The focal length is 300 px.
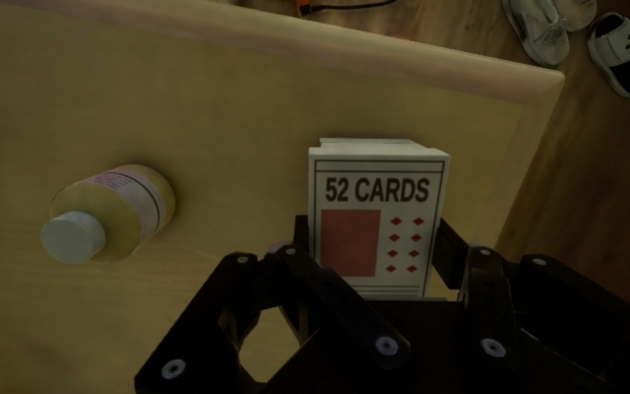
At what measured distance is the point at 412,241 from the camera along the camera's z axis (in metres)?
0.151

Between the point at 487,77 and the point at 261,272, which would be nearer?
the point at 261,272

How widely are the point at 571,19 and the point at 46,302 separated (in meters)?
1.246

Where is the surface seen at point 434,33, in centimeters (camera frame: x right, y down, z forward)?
(35.2, -48.0, 88.1)

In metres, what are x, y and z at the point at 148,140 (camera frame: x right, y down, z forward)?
(-0.123, -0.042, 0.220)

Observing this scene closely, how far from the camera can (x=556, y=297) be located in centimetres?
11.1

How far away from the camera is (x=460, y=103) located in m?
0.209

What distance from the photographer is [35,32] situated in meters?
0.197

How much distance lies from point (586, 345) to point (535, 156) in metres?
1.121

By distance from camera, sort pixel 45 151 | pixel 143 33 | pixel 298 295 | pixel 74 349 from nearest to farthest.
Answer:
pixel 298 295 < pixel 143 33 < pixel 45 151 < pixel 74 349

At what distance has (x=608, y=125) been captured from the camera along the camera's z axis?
3.153 feet

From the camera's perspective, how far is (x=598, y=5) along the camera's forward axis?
2.791ft

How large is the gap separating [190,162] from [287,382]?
0.192 m

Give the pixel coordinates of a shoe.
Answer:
(524,17)

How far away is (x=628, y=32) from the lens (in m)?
0.807

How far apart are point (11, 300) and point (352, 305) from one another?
346 mm

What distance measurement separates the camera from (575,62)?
901 mm

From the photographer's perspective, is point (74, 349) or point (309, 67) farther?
point (74, 349)
